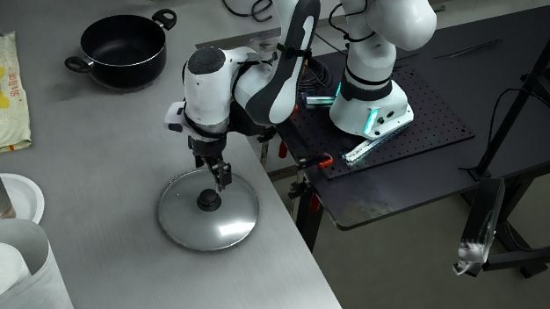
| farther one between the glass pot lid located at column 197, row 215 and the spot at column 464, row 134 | The spot at column 464, row 134 |
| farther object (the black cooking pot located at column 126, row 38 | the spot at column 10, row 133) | The black cooking pot located at column 126, row 38 |
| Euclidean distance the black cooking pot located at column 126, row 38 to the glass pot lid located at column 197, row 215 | 0.72 metres |
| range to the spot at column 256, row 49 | 1.95 metres |
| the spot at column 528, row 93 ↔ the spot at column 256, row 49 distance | 0.97 metres |
